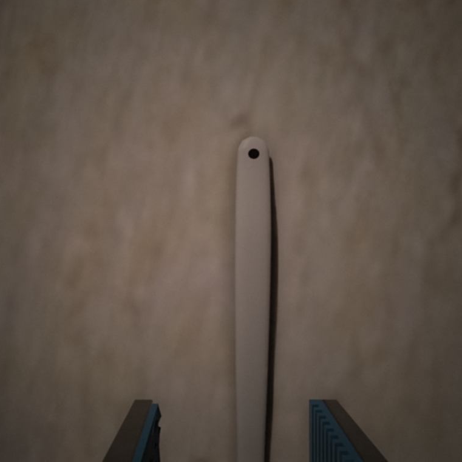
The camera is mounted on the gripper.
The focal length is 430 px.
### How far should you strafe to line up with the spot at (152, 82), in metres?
Something like 0.031 m to the left.

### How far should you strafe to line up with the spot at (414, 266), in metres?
Something like 0.072 m to the right.

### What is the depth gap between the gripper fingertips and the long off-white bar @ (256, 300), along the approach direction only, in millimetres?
24 mm along the approach axis.

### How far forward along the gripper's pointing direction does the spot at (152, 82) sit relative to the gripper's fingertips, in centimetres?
3.3 cm forward.

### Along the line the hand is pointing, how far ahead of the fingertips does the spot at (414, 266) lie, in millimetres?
Around 32 mm forward.

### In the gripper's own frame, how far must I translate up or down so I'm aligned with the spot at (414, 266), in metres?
The gripper should go 0.051 m up.

